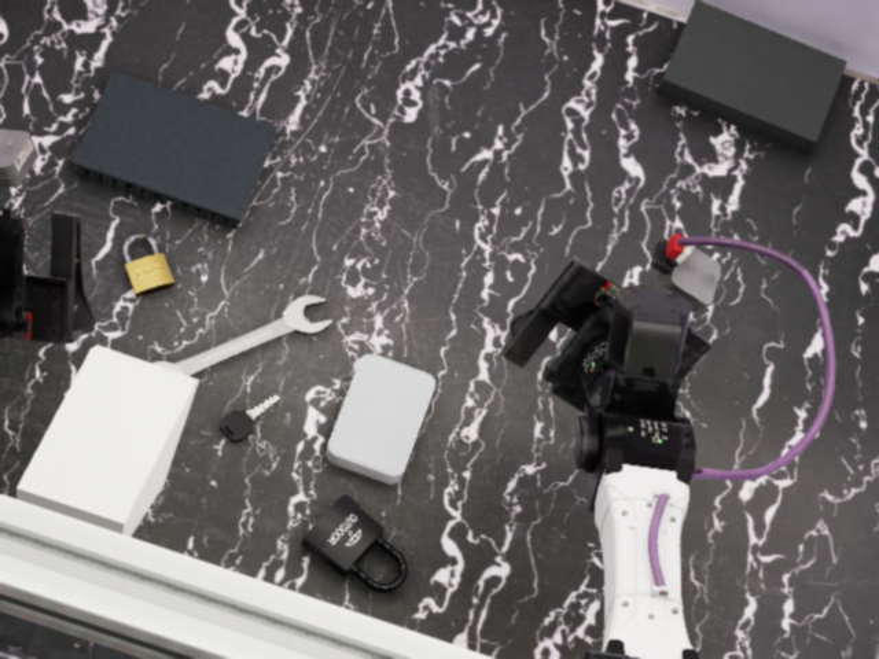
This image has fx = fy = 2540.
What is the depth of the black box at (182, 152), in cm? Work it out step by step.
True span: about 16.0 cm
Opposite edges: (90, 121), (258, 179)
Span in pixels = sqrt((258 - 90)^2 + (179 - 121)^2) = 178 px
Depth = focal length * true span / span in pixels = 2540 * 16.0 / 178 = 228.3 cm
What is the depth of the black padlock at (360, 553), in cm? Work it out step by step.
True span: about 8.9 cm
Opposite edges: (321, 516), (397, 588)
Span in pixels = sqrt((397 - 321)^2 + (588 - 516)^2) = 105 px
Depth = focal length * true span / span in pixels = 2540 * 8.9 / 105 = 215.3 cm
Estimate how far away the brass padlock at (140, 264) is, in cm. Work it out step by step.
True span: about 3.6 cm
Opposite edges: (126, 270), (164, 256)
Span in pixels = sqrt((164 - 126)^2 + (270 - 256)^2) = 40 px
Depth = focal length * true span / span in pixels = 2540 * 3.6 / 40 = 228.6 cm
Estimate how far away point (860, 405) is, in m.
2.311
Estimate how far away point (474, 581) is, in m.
2.187
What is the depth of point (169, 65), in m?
2.365
